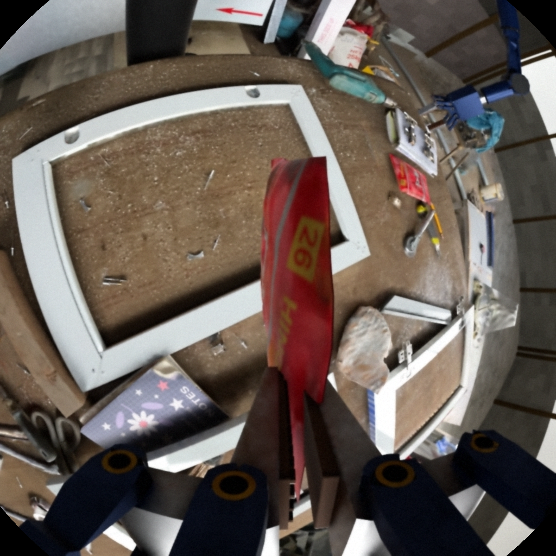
Q: distance camera point <134, 391>
1: 43.8 cm
2: 29.8 cm
A: 2: 29.8 cm
Q: between the light grey bar seen at <391, 301> and the brown wooden block seen at <22, 318> which is further from camera
1: the brown wooden block
2: the light grey bar
A: 2: the light grey bar
Q: How much farther away does the red hinge packet seen at <295, 208> sit than point <337, 507>?
1: 2.9 cm
2: 4.6 cm
3: 7.3 cm
4: 1.8 cm
A: 2: 4.6 cm
